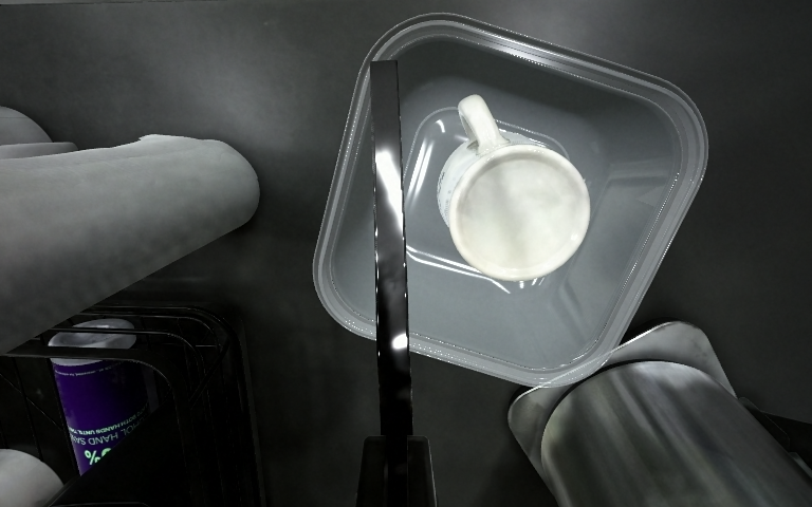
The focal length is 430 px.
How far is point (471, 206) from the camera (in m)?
0.225
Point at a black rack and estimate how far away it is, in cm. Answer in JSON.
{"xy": [152, 362], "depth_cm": 22.3}
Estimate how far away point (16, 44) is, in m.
0.300
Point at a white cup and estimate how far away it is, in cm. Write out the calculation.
Position in the image: (539, 203)
Edges: (461, 254), (540, 145)
Size in pixels = √((540 − 461)² + (254 − 145)²) = 135 px
Physical size ≈ 6.8 cm
Distance = focal length × physical size / size in pixels = 430 × 6.8 / 135 = 21.7 cm
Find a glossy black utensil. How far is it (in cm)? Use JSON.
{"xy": [386, 350], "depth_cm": 12.8}
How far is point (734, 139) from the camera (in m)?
0.290
